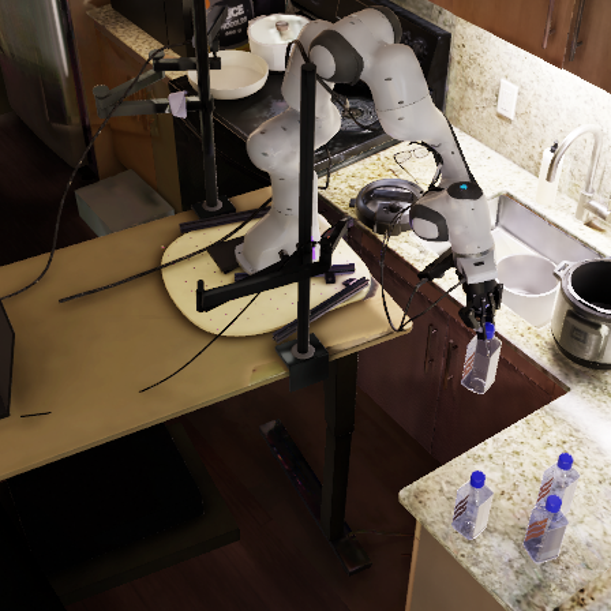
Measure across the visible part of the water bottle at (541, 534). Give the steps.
Real size ≈ 7.7 cm
Opposite edges: (526, 530), (563, 540)
Size in the image = √((563 - 526)² + (540 - 530)²) = 38 px
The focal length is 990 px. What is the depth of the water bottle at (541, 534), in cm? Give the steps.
Depth = focal length × real size / size in the image = 990 × 7.7 / 38 = 200.6 cm
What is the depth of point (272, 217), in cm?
240.5
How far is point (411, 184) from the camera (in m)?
3.059
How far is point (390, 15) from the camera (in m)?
1.989
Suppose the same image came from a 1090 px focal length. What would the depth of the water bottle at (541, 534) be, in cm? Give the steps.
Depth = focal length × real size / size in the image = 1090 × 7.7 / 38 = 220.9 cm
